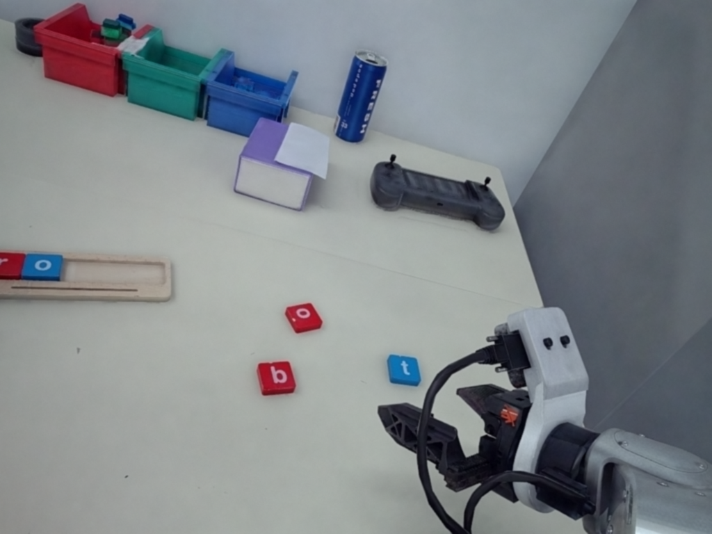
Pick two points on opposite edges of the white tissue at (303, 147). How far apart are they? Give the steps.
Physical span ~ 6.6 cm
Opposite edges: (283, 140), (328, 157)
Span in the image = sqrt((328 - 283)**2 + (157 - 140)**2) = 48 px
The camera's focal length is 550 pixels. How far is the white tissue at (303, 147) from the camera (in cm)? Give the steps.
Depth = focal length * physical span / span in the image = 550 * 6.6 / 48 = 75.6 cm
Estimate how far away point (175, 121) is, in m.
0.842
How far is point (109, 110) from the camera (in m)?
0.812
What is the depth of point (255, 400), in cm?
50.9
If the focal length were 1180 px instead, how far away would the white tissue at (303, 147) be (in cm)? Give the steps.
Depth = focal length * physical span / span in the image = 1180 * 6.6 / 48 = 162.2 cm
